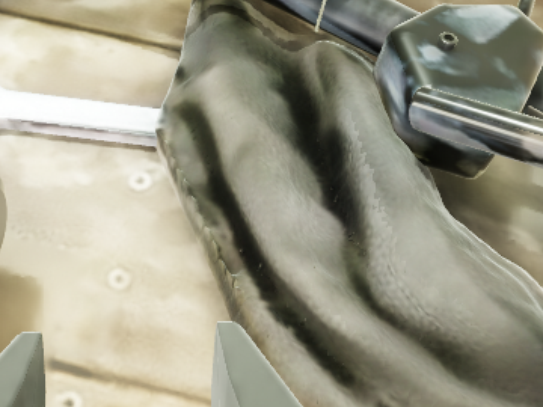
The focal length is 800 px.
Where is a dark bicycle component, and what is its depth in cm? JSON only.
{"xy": [469, 110], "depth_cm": 25.2}
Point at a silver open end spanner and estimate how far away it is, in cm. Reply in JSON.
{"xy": [11, 107], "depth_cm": 30.3}
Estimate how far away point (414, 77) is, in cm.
27.0
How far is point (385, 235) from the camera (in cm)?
25.1
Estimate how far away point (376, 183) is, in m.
0.260
